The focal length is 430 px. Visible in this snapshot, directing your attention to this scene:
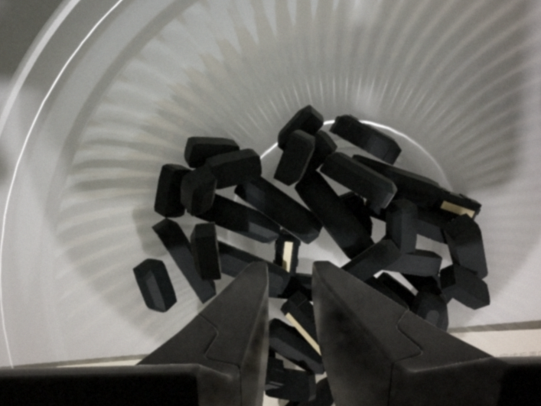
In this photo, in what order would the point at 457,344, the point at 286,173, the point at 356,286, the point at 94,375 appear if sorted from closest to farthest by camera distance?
the point at 94,375 < the point at 457,344 < the point at 356,286 < the point at 286,173

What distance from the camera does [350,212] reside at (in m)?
0.130

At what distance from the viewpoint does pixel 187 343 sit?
0.066m

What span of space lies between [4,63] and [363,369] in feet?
0.443

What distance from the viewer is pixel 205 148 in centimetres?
12.1

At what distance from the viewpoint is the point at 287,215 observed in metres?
0.129

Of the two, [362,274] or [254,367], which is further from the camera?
[362,274]

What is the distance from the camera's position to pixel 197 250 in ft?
0.363

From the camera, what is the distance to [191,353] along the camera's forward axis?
0.063 m

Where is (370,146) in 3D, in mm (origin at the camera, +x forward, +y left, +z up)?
(128, -30, 17)

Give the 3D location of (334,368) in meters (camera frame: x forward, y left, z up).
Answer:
(0.089, -0.013, -0.034)

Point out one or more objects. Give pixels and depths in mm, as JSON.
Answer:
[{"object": "black toy brick", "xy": [265, 217], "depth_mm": 133}]

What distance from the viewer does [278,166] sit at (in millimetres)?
121

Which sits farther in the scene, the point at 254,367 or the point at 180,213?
the point at 180,213

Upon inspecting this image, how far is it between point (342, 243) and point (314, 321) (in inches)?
0.97

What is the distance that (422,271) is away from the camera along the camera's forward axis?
12.8 cm
